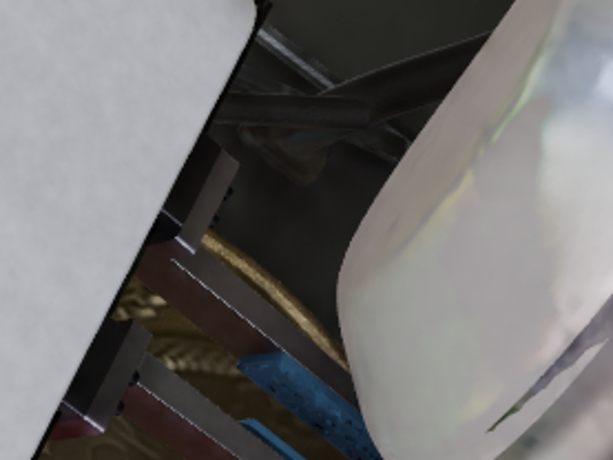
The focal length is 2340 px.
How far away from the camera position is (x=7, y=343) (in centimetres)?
49.4

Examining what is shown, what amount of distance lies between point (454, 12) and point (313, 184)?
179 mm

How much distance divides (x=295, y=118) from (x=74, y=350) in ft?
1.38

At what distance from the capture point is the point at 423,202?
0.52 metres

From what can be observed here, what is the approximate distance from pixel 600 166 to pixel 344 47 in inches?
21.16

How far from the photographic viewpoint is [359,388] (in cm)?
54.5

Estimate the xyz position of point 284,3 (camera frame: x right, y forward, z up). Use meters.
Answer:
(-0.010, 1.019, 0.099)

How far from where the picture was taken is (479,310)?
500 millimetres

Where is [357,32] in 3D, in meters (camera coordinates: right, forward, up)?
(0.023, 1.037, 0.088)

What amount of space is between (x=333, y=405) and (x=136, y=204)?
8.0cm

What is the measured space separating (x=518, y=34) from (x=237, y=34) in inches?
2.56

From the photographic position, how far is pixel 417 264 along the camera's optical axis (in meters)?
0.51

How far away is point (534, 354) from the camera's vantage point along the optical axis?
1.619 feet

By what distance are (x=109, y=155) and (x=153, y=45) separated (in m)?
0.03

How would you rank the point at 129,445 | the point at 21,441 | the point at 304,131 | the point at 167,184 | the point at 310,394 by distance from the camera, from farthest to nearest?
the point at 304,131 > the point at 129,445 > the point at 310,394 > the point at 167,184 > the point at 21,441

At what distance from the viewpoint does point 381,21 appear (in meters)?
1.05

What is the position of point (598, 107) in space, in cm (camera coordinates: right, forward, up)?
(6.2, 49.8, 2.6)

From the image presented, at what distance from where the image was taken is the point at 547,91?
19.80 inches

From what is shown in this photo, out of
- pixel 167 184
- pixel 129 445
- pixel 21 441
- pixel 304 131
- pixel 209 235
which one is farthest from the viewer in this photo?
pixel 304 131

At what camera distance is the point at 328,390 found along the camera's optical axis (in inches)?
22.19

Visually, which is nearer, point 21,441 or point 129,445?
point 21,441

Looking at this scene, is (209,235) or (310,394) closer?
(310,394)

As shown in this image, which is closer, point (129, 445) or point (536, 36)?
point (536, 36)
